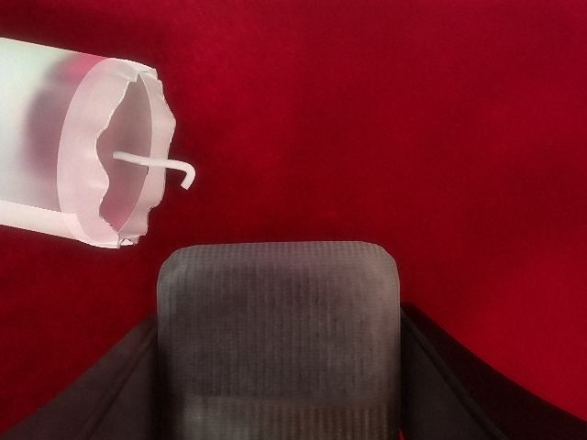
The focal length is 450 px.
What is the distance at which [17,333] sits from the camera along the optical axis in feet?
0.471

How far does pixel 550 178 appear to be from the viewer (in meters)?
0.144

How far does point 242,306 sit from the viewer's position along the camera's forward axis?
9.5 cm

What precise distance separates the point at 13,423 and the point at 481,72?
186mm

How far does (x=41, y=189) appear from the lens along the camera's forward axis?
0.328ft

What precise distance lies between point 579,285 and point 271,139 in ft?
0.353

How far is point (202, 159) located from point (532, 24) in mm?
115

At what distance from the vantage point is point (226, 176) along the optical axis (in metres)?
0.144

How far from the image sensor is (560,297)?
0.143 m

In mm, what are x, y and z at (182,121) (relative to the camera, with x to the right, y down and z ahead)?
(-35, -32, 145)

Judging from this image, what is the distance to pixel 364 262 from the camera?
0.319 ft

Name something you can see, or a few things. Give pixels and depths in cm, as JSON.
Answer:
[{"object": "white cylinder", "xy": [87, 142], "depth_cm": 9.6}]

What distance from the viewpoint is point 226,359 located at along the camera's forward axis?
0.309 feet

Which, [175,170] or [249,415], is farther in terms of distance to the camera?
[175,170]

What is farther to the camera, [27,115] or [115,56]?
[115,56]

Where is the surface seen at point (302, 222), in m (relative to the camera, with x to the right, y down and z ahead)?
(0.003, 0.001, 0.144)

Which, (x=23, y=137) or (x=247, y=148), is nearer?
(x=23, y=137)

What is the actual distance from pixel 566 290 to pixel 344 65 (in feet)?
0.329
